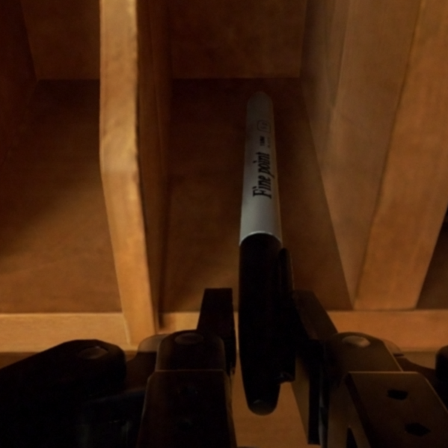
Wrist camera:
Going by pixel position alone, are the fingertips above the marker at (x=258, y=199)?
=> no
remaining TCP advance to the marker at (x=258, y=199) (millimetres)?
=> ~28 mm
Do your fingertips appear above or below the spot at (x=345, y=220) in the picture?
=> below
